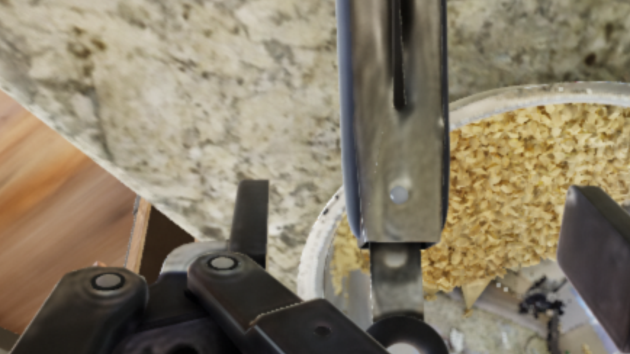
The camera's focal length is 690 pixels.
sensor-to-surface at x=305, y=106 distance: 374 millimetres
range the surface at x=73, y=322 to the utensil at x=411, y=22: 117 millimetres
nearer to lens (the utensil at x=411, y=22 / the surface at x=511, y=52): The utensil at x=411, y=22
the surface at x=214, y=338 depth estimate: 114 millimetres
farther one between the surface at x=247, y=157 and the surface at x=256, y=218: The surface at x=247, y=157
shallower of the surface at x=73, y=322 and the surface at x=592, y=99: The surface at x=73, y=322
